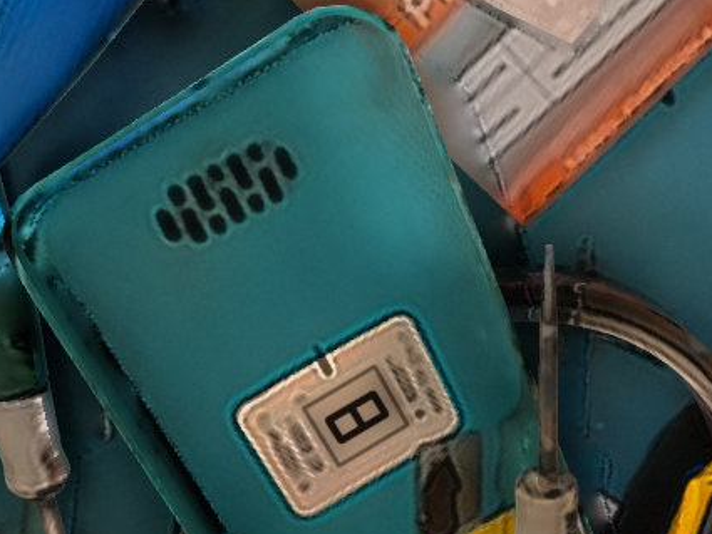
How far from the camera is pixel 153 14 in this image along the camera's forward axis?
0.138 m

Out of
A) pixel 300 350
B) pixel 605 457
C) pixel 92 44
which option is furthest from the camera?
pixel 605 457

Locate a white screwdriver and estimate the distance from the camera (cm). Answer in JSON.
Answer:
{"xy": [538, 486], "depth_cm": 14.8}

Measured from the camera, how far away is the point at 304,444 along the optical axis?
0.150m

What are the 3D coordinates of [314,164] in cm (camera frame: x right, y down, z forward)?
(-0.5, -1.2, 13.4)

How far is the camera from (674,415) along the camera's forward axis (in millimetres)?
172

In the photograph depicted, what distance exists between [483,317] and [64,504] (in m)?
0.063

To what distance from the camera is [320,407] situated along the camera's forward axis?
149 mm

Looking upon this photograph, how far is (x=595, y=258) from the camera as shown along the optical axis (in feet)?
0.527

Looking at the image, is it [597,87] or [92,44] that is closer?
[92,44]

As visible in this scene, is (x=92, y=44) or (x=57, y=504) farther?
(x=57, y=504)

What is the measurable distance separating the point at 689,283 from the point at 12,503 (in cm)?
10.0

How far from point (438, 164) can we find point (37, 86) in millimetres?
44

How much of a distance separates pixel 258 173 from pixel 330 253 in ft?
0.046

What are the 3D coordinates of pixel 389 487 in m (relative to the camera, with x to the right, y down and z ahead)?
(0.005, 0.031, 0.158)

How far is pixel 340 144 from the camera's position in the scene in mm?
134

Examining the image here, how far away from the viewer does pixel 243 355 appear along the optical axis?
0.142 meters

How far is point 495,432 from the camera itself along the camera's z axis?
0.521 ft

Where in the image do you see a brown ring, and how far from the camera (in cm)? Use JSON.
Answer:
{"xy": [649, 325], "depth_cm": 15.7}
